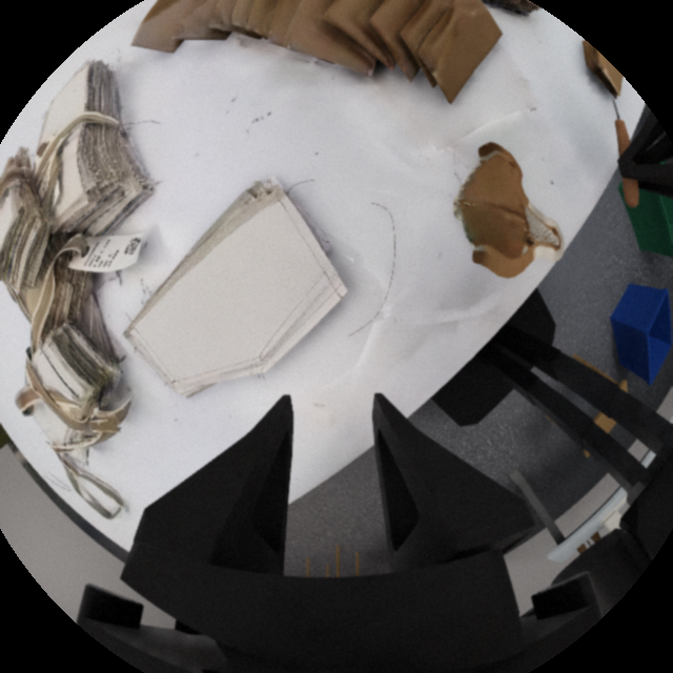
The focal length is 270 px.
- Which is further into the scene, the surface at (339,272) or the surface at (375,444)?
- the surface at (339,272)
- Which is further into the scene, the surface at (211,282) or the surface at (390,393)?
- the surface at (390,393)
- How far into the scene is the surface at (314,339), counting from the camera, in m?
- 0.200m
